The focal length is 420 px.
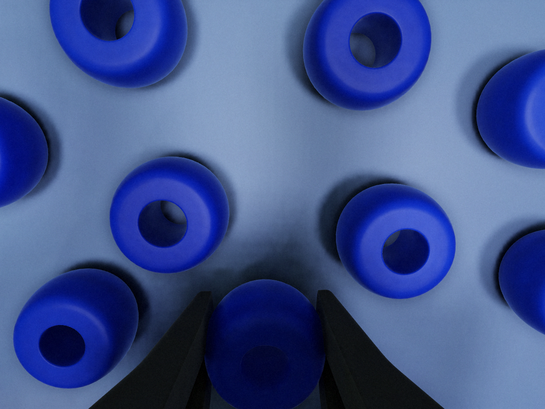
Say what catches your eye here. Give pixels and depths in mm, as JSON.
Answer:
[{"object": "blue bead", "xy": [259, 370], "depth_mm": 99}]

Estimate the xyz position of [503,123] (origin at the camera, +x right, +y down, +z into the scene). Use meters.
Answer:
(0.053, -0.019, 0.098)

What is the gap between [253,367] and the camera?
9.8 centimetres

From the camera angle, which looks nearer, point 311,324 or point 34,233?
point 311,324

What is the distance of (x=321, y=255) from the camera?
12.1cm

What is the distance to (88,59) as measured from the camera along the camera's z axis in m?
0.089

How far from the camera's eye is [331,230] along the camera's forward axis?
0.119 m

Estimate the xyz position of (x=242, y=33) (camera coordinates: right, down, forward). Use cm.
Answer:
(-0.8, -4.4, 10.8)

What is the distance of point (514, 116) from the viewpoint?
0.095 m

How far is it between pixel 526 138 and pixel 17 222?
0.429ft

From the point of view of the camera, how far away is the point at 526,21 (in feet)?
0.358

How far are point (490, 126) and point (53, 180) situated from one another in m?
0.114

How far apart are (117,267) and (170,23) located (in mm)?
68

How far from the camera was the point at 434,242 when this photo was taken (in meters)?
0.098

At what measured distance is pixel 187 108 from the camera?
0.112m

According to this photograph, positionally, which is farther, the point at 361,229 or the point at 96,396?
the point at 96,396

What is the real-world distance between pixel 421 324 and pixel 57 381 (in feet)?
0.327

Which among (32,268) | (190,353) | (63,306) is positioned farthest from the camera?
(32,268)
